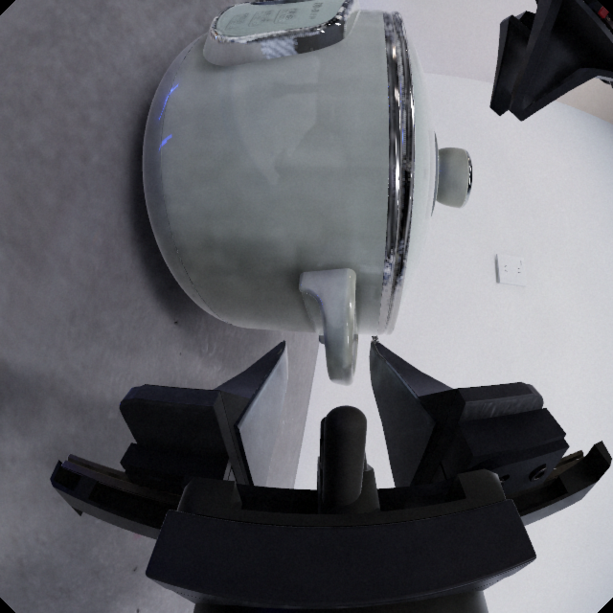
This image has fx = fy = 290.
Find the gripper-frame vertical offset from the pointing axis to the clear lid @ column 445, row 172.
[A] down: 91 mm [B] up: 91 mm
-> B
Side offset from my fingertips to the clear lid?
[A] right: 80 mm [B] left: 80 mm
-> A
Looking at this frame, how far are the fingertips from point column 141, row 151?
[A] 151 mm [B] 226 mm
-> A
